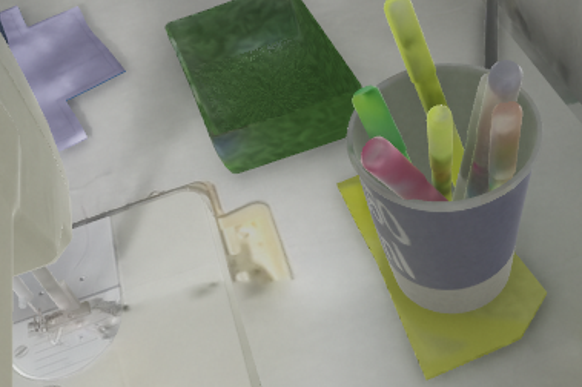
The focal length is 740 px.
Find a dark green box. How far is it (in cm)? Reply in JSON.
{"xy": [283, 109], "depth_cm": 48.6}
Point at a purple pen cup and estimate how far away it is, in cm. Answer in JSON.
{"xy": [475, 267], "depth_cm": 33.4}
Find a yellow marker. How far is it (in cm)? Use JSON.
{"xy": [403, 19], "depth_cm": 31.9}
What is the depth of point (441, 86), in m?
0.351
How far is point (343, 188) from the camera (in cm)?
43.2
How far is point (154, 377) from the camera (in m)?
0.369
